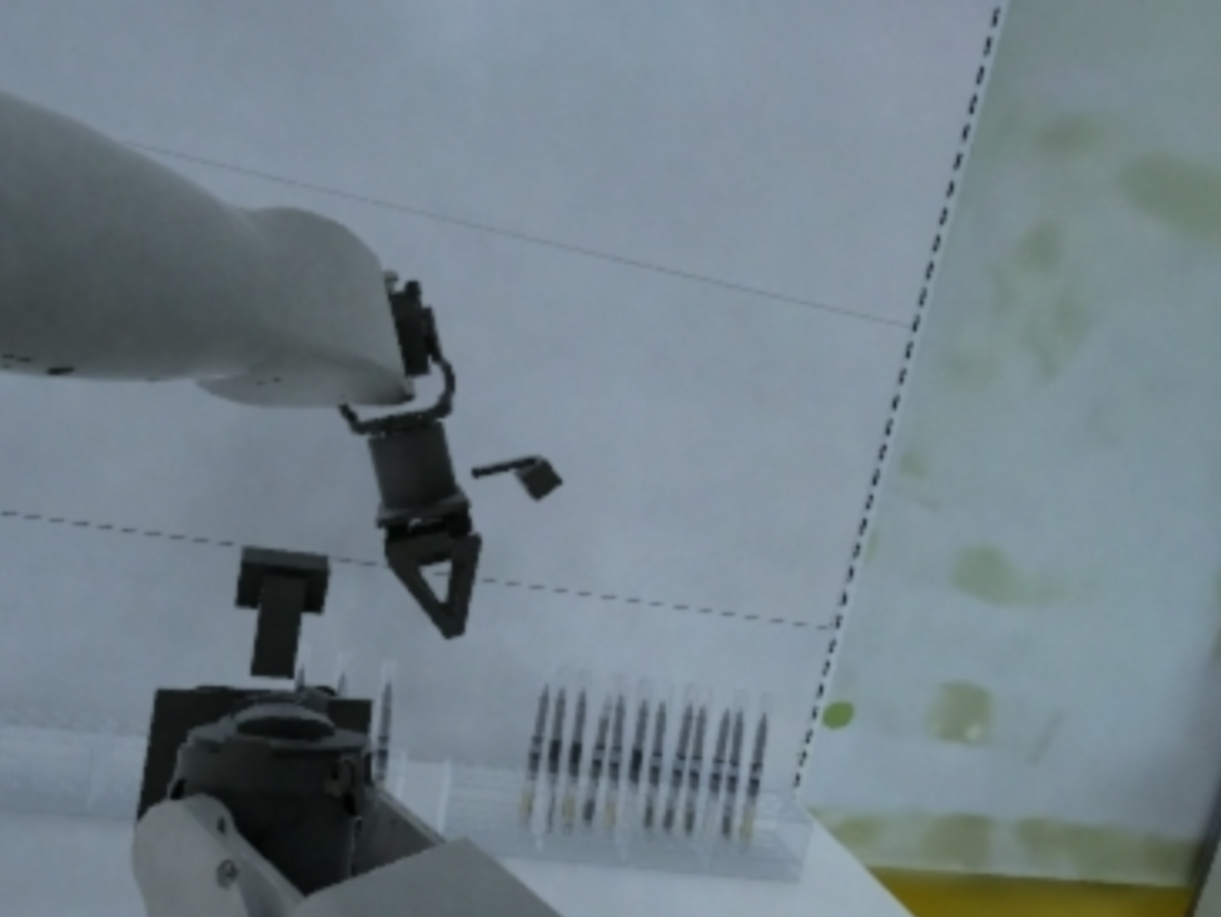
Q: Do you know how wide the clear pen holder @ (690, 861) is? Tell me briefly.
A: About 0.07 m.
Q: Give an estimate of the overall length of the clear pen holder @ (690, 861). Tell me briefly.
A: It's about 0.31 m long.
